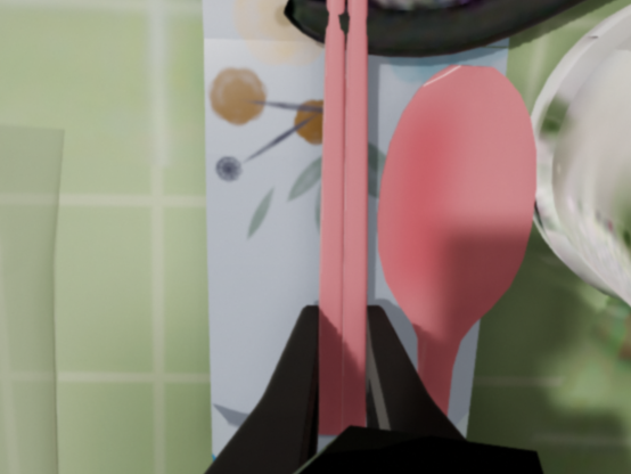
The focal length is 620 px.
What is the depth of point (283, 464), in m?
0.085
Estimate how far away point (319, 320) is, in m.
0.132
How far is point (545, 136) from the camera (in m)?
0.125
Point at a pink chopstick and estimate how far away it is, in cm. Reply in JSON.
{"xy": [327, 403], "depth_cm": 13.8}
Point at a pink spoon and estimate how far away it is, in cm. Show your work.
Pixel: (486, 171)
Edges: (377, 230), (526, 248)
Size in the image = √((526 − 377)² + (248 − 230)²) = 150 px
Real size ≈ 3.2 cm
Distance = focal length × real size ÷ size in the image = 620 × 3.2 ÷ 150 = 13.2 cm
